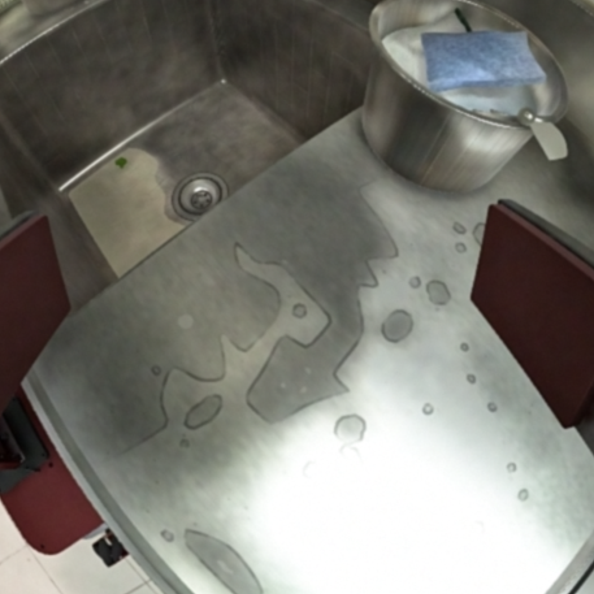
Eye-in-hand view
**Question:** Checking: how far is the spot at (x=12, y=462) from my camera right now?
[A] 390 millimeters
[B] 629 millimeters
[C] 242 millimeters
[D] 150 millimeters
**Answer:** B

**Question:** The blue sponge @ (x=452, y=70) — depth?
[A] 482 millimeters
[B] 1496 millimeters
[C] 274 millimeters
[D] 850 millimeters
**Answer:** C

**Question:** Which is at a greater distance from the camera, the spot at (x=17, y=264) or the spot at (x=33, y=46)?
[A] the spot at (x=33, y=46)
[B] the spot at (x=17, y=264)
**Answer:** A

**Question:** Please report the distance between the lens and the spot at (x=519, y=324).
[A] 310 millimeters
[B] 143 millimeters
[C] 66 millimeters
**Answer:** C

**Question:** Which is further into the scene, the spot at (x=285, y=105) or the spot at (x=70, y=66)?
[A] the spot at (x=70, y=66)
[B] the spot at (x=285, y=105)
**Answer:** B

**Question:** Depth of the spot at (x=138, y=137) from the viewer?
[A] 812 millimeters
[B] 1221 millimeters
**Answer:** A

